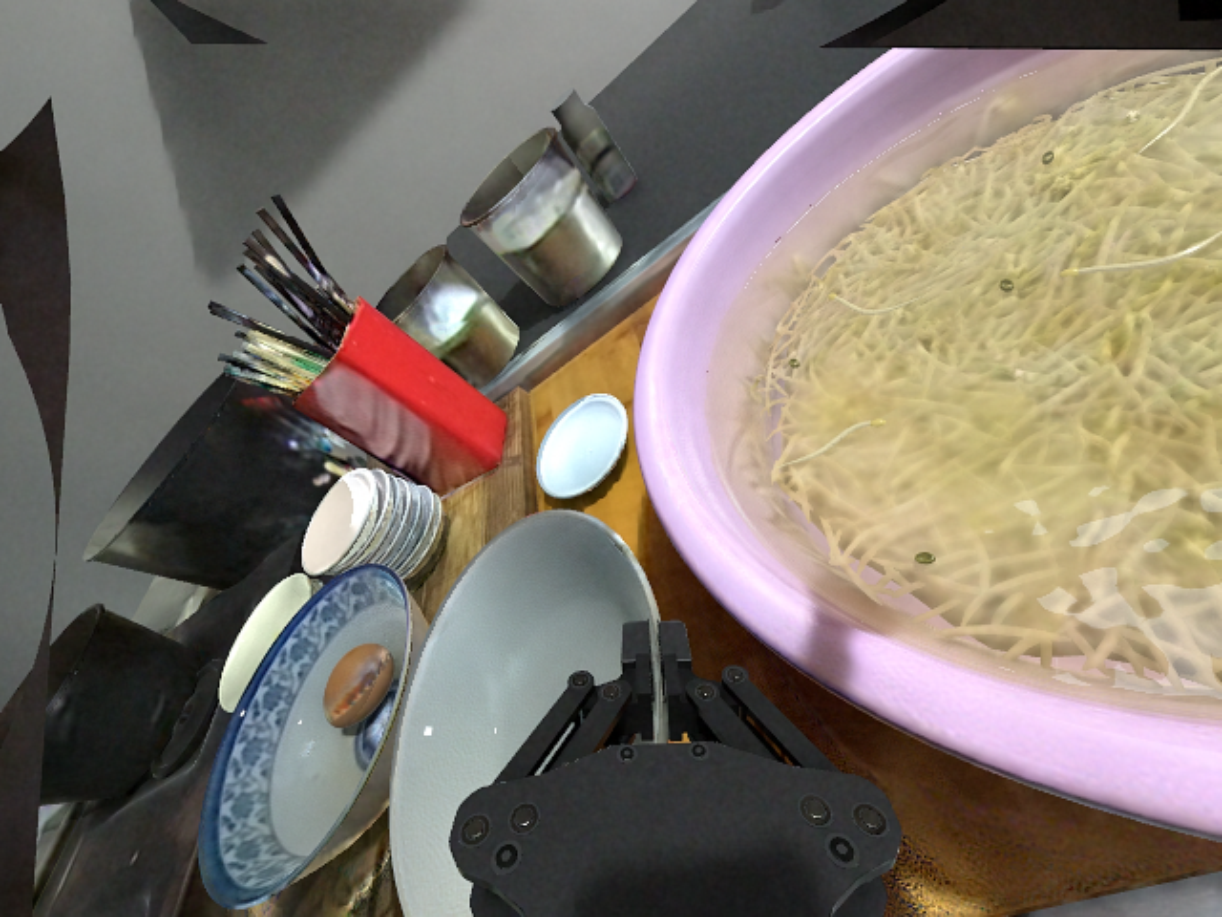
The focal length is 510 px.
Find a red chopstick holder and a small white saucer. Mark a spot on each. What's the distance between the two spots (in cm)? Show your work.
Red chopstick holder: pixel (442, 413), depth ≈ 44.3 cm
Small white saucer: pixel (581, 453), depth ≈ 43.3 cm
Offset in the image plane ≈ 12.7 cm
Depth offset = 44.3 - 43.3 = 1.0 cm
Total distance = sqrt(offset in the image plane^2 + depth offset^2) = sqrt(12.7^2 + 1.0^2) = 12.7 cm
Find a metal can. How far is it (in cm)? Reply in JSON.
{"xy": [541, 243], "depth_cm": 49.3}
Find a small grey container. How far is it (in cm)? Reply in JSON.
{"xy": [577, 115], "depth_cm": 55.7}
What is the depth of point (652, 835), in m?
0.101
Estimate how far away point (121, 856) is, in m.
0.452
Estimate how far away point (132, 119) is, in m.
0.855
